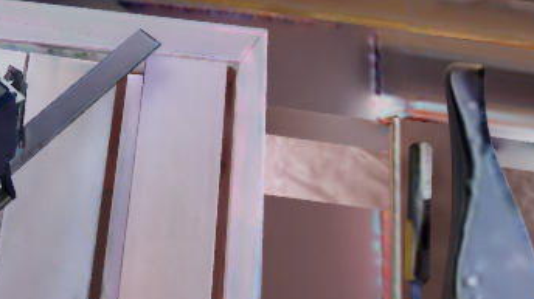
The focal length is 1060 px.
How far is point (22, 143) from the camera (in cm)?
81.2
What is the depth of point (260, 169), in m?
0.871
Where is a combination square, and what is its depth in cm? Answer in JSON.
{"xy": [31, 134], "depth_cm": 81.8}
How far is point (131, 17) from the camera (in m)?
0.935
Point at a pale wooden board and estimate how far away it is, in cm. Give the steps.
Location: (180, 265)
Edges: (127, 206), (217, 215)
Size in the image = √((217 − 127)² + (215 − 206)²) = 90 px
True size ≈ 7.0 cm
Distance from the camera = focal length × true size ÷ size in the image = 1060 × 7.0 ÷ 90 = 82.4 cm
